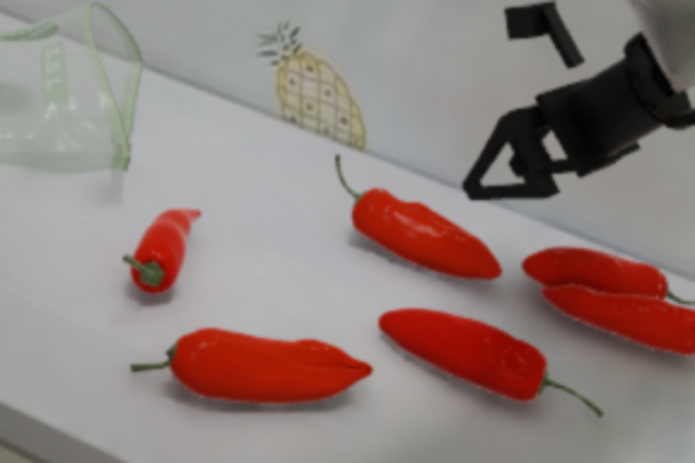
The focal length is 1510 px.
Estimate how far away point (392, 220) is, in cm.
120.5
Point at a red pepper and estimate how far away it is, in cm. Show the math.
Location: (442, 239)
Edge pixels: (352, 196), (494, 279)
Size in pixels = √((494 − 352)² + (279 − 196)²) = 164 px
True size ≈ 13.1 cm
Depth = focal length × true size ÷ size in pixels = 1510 × 13.1 ÷ 164 = 120.6 cm
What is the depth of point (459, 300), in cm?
117.3
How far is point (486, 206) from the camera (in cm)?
138.2
